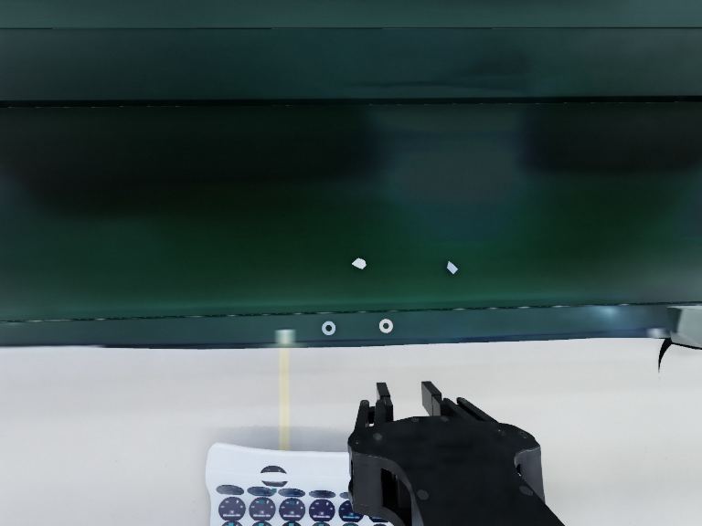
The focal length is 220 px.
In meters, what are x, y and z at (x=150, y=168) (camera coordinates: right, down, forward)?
(-0.230, -0.109, 0.257)

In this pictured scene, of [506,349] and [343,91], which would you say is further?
[343,91]

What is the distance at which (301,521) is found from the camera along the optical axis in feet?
0.704

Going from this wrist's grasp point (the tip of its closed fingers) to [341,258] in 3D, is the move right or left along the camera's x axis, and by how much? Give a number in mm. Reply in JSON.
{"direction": "left", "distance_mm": 52}

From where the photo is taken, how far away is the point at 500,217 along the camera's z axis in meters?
0.259

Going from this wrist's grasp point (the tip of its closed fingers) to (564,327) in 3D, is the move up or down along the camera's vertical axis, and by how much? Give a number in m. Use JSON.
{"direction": "up", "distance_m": 0.032}

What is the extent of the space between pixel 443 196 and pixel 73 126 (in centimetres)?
43.8

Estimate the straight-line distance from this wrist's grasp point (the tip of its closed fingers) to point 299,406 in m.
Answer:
0.118

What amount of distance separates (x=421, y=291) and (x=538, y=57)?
31.8 cm

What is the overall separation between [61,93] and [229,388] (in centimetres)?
38.3

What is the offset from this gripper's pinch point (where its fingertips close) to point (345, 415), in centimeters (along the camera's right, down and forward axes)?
(-4.6, 5.4, 5.7)

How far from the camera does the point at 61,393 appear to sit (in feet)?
0.736

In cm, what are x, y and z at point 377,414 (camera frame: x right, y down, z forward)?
(1.6, 9.1, 13.4)

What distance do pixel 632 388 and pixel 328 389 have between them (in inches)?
12.59

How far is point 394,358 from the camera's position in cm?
23.2

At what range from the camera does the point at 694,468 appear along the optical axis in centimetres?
22.9

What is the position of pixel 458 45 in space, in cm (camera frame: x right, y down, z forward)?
(13.0, -26.3, 27.0)

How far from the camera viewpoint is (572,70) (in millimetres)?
270

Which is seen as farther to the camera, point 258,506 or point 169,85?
point 169,85

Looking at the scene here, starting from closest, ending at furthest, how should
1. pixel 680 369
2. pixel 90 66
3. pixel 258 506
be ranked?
pixel 258 506 < pixel 680 369 < pixel 90 66

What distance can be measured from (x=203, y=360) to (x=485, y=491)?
0.249 meters

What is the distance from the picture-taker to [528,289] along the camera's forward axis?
0.252m

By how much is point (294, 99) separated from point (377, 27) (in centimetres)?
13.5

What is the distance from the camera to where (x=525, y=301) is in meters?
0.251

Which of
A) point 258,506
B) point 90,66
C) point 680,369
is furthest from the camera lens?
point 90,66

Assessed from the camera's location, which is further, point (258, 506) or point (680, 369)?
point (680, 369)

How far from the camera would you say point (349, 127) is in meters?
0.266
